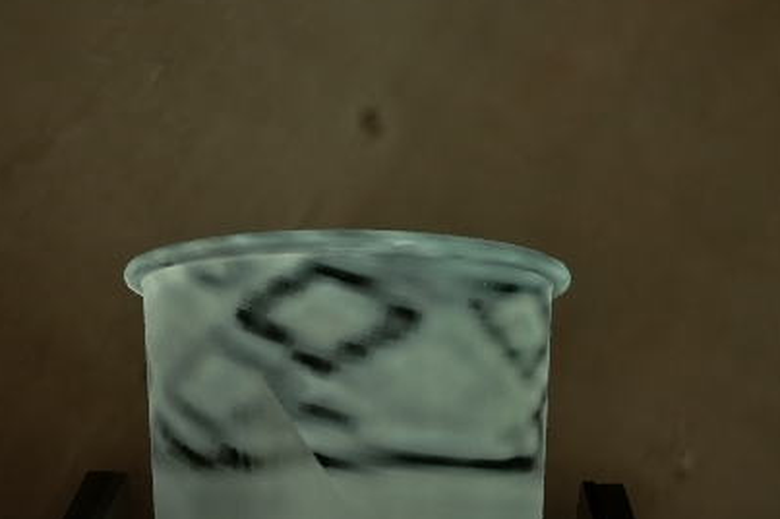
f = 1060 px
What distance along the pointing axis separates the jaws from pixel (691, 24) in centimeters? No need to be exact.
7 cm
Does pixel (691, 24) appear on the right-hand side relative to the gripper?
yes
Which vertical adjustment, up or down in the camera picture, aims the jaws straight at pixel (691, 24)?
up
